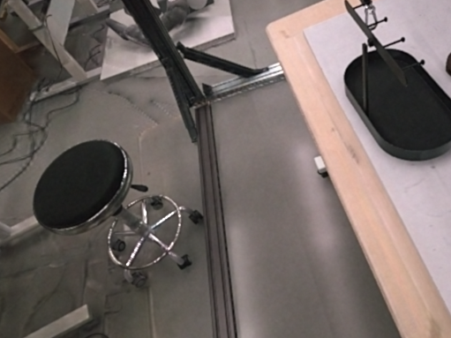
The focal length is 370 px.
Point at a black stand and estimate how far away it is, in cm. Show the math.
Position in the image: (398, 123)
Edges: (353, 107), (417, 60)
Size in pixels = √((417 − 353)² + (107 − 60)²) = 79 px
Actual size ≈ 16.8 cm
Depth = focal length × actual size / size in pixels = 370 × 16.8 / 79 = 78.7 cm
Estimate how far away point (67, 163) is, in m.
1.147
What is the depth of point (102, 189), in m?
1.053
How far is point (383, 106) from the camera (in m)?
0.763
